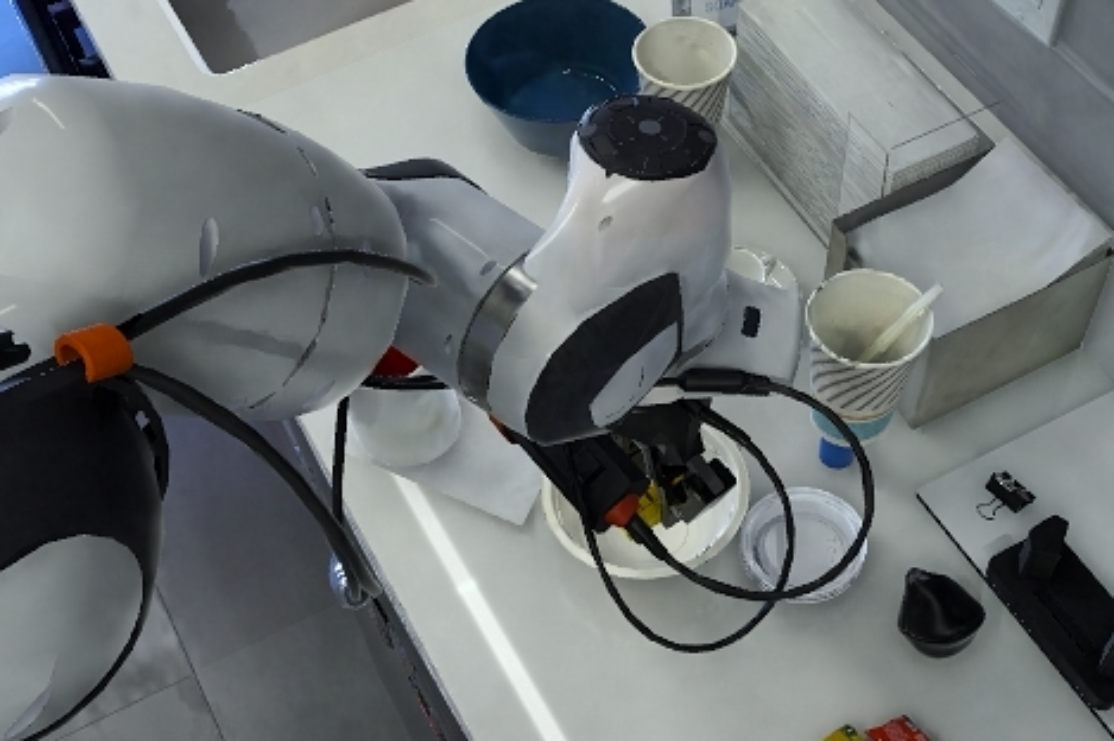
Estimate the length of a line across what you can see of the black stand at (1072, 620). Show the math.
Real size ≈ 6.4 cm
Edge pixels: (1042, 646), (1108, 592)
Apparent size = √((1108 - 1042)² + (646 - 592)²) = 85 px
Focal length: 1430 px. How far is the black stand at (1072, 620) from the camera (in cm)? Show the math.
Depth = focal length × real size / apparent size = 1430 × 6.4 / 85 = 107.7 cm
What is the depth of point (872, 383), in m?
0.990
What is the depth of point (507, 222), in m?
0.724
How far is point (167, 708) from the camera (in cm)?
202.4
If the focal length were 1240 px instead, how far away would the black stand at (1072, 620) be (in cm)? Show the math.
Depth = focal length × real size / apparent size = 1240 × 6.4 / 85 = 93.4 cm
